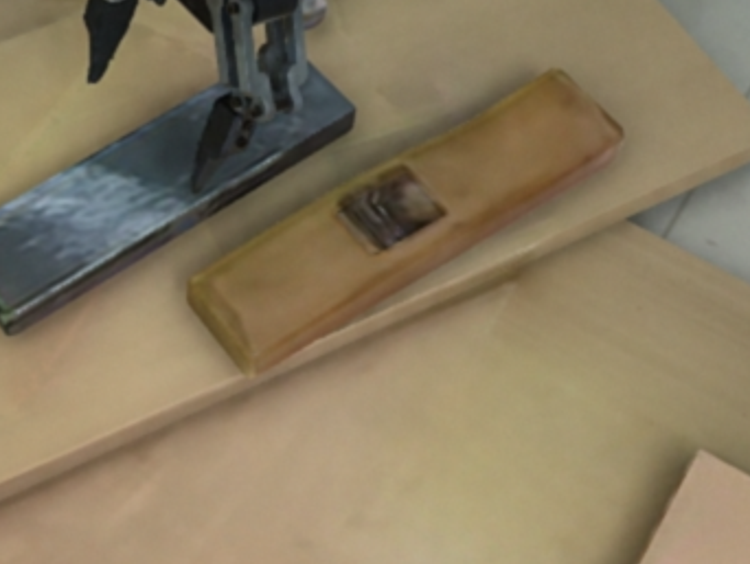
Judging by the image, how wide do you think the wooden hand plane at (384, 216) is? Use a full sentence. -> Width-wise, the wooden hand plane at (384, 216) comes in at 5.9 cm.
Let me know the depth of the wooden hand plane at (384, 216). Use a full sentence. -> The wooden hand plane at (384, 216) lies at roughly 69.0 cm from the camera.
